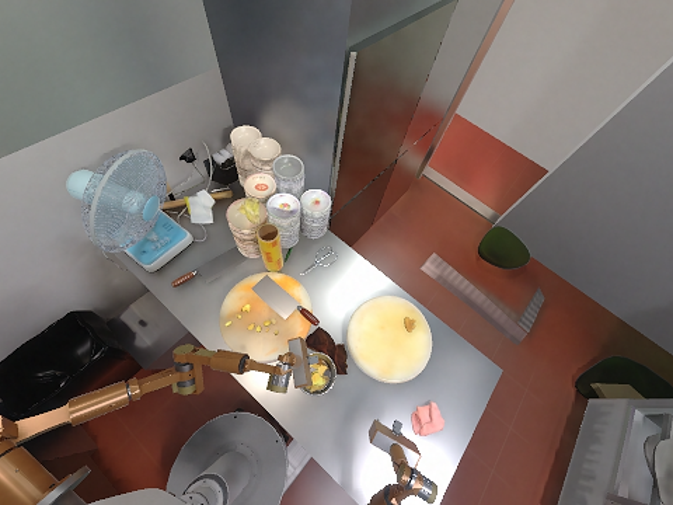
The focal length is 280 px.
- the yellow cling film roll at pixel (268, 248) camera depth: 1.15m.
- the steel cleaver at pixel (276, 295) camera depth: 1.24m.
- the surface at (46, 232) camera depth: 1.17m.
- the thick pale round cutting board at pixel (368, 341) camera depth: 1.21m.
- the surface at (331, 100) camera depth: 0.94m.
- the surface at (483, 421) camera depth: 1.90m.
- lens-to-surface at (223, 392) distance: 1.85m.
